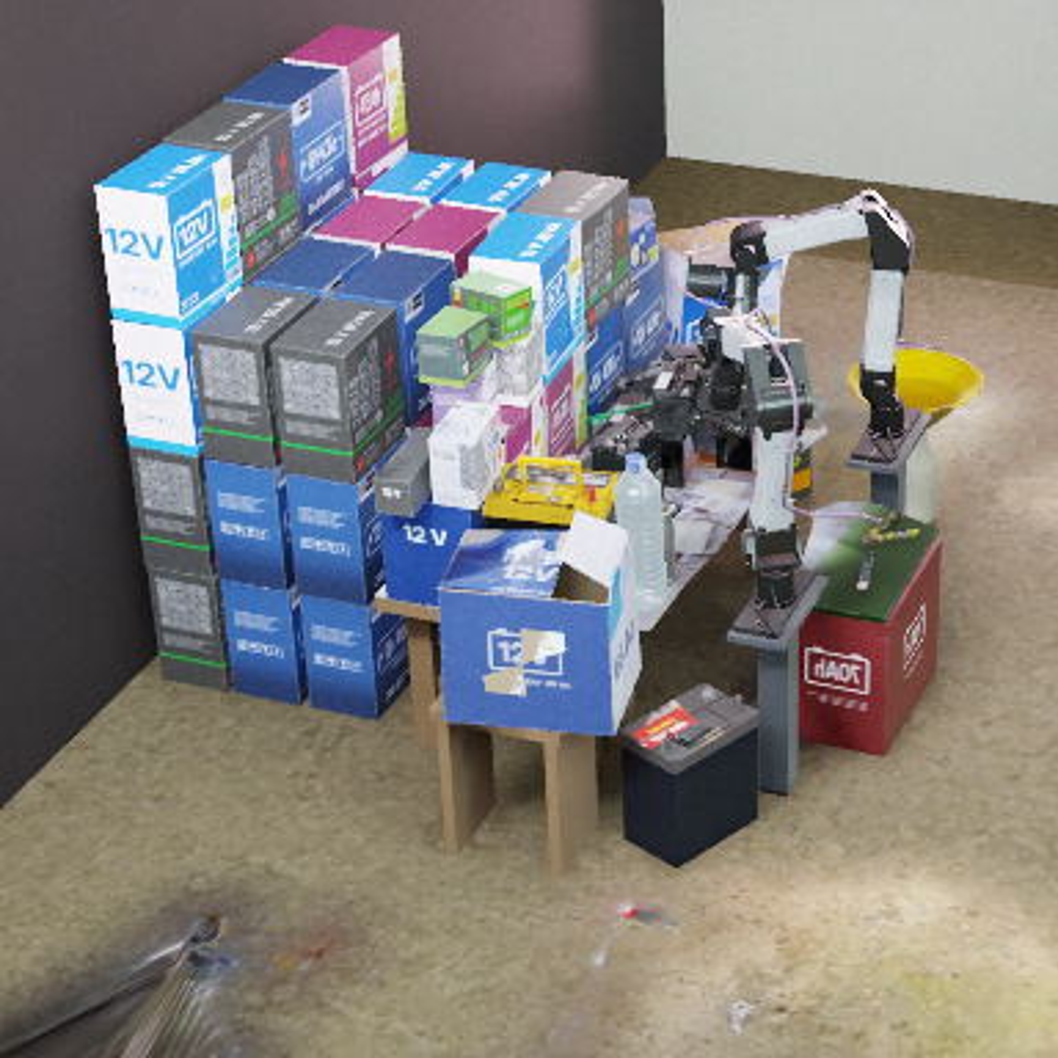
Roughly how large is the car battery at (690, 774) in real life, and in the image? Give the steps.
Actual size ≈ 28.1 cm
Edges: (690, 688), (690, 862)
Size in the image = 862 − 688 = 174 px
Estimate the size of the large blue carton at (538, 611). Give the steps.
Actual size ≈ 31.0 cm
Edges: (534, 531), (544, 729)
Size in the image = √((544 − 534)² + (729 − 531)²) = 198 px
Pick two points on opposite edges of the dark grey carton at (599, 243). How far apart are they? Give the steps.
Actual size ≈ 25.0 cm
Edges: (559, 173), (628, 294)
Size in the image = √((628 − 559)² + (294 − 173)²) = 139 px
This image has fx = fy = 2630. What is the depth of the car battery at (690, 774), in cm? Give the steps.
Depth = focal length × actual size / size in the image = 2630 × 28.1 / 174 = 424.7 cm
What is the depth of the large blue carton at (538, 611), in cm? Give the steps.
Depth = focal length × actual size / size in the image = 2630 × 31.0 / 198 = 411.8 cm
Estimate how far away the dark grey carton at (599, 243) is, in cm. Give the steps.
Depth = focal length × actual size / size in the image = 2630 × 25.0 / 139 = 473.0 cm
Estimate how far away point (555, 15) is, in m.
6.09
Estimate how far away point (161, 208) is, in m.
4.26
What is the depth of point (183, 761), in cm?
453.0
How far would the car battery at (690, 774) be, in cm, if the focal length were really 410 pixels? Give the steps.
Depth = focal length × actual size / size in the image = 410 × 28.1 / 174 = 66.2 cm
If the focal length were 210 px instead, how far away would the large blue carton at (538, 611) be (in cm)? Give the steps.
Depth = focal length × actual size / size in the image = 210 × 31.0 / 198 = 32.9 cm
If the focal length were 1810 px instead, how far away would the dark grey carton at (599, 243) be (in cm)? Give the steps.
Depth = focal length × actual size / size in the image = 1810 × 25.0 / 139 = 325.5 cm
